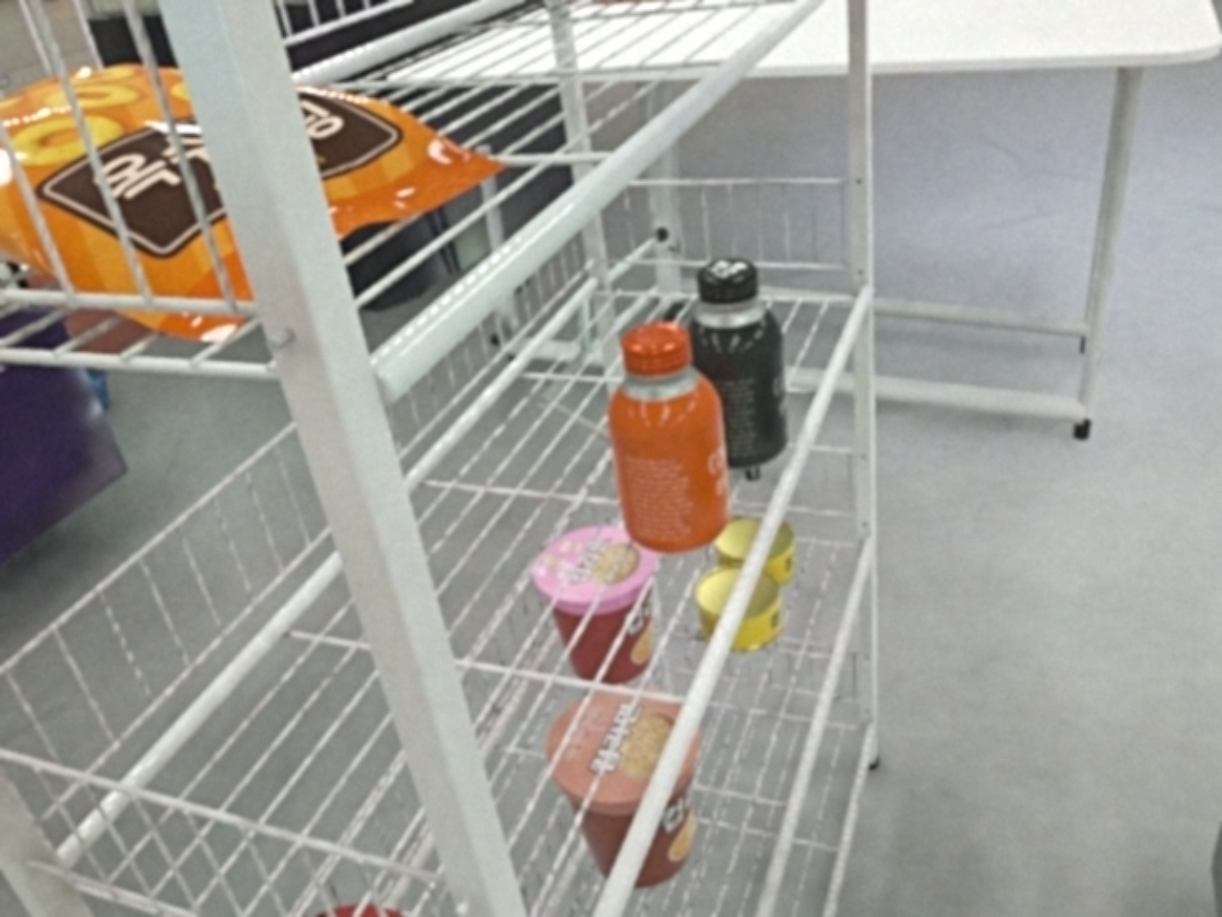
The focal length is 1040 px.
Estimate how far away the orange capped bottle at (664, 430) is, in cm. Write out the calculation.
Actual size ≈ 13.2 cm
Endpoints: (655, 323), (676, 553)
Size in pixels = √((676 - 655)² + (553 - 323)²) = 231 px
Depth = focal length · actual size / size in pixels = 1040 · 13.2 / 231 = 59.4 cm
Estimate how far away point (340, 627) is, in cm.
152.6
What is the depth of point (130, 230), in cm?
28.3
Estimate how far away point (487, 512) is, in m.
1.742
